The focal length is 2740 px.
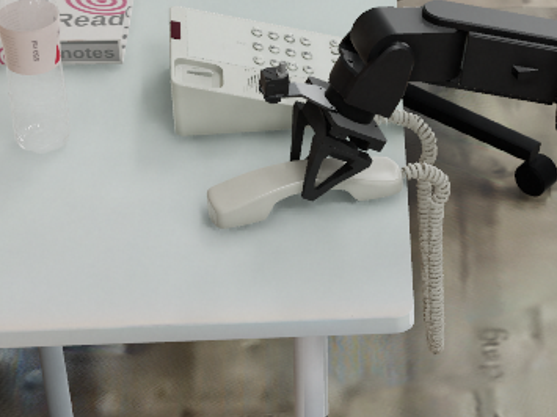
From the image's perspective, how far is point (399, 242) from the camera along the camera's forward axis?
2.812m

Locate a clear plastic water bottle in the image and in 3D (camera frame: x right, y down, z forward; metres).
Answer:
[32, 43], at (-0.258, -0.173, 2.889)

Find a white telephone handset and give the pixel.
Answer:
(265, 188)

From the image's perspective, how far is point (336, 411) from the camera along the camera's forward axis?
12.421 feet

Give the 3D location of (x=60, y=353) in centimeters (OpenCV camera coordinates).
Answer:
(-29.4, 19.6, 370.5)

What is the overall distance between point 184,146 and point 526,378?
1.009 meters

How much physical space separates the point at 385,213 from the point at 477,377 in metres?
1.021

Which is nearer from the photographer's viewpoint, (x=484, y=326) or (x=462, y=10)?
(x=462, y=10)

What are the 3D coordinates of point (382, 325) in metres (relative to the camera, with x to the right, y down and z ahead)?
(0.103, 0.116, 2.714)

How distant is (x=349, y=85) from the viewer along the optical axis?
9.133 feet

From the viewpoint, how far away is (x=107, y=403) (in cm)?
382.2

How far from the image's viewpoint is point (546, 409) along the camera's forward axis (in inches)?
148.38

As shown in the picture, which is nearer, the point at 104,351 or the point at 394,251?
the point at 394,251

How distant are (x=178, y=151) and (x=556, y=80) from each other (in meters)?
0.435

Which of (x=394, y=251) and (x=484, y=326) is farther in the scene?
(x=484, y=326)

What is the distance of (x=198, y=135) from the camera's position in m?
2.993

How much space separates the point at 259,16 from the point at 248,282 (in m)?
0.520

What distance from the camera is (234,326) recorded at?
2.716 meters

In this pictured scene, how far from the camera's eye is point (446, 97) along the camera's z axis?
4.428 m

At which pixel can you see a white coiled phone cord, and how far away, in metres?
(430, 284), 2.993 metres
